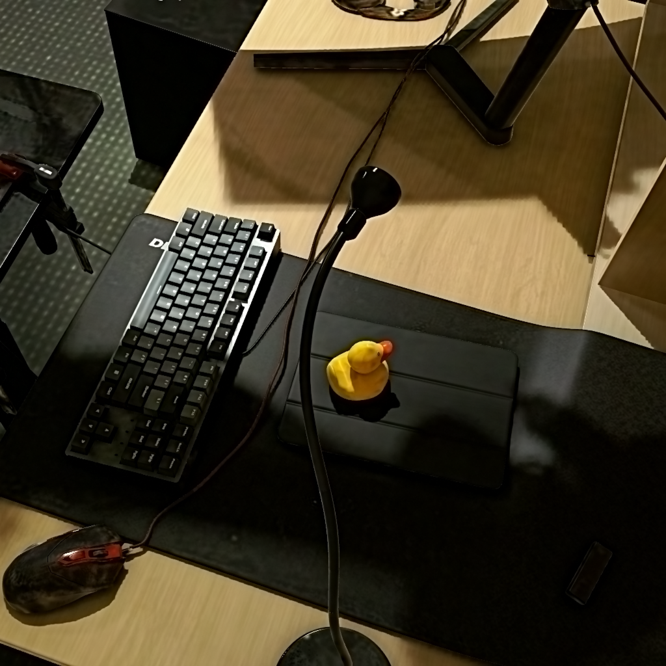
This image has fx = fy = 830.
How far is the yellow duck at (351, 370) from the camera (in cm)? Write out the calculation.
Physical size ≈ 7.1 cm
Endpoints: (326, 370), (388, 370)
Size in pixels = 388 − 326 = 62 px
Distance from the camera = focal length × physical size / size in pixels = 830 × 7.1 / 62 = 95.0 cm
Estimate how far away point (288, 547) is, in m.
0.87
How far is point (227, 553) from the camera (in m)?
0.86
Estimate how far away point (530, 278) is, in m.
1.07
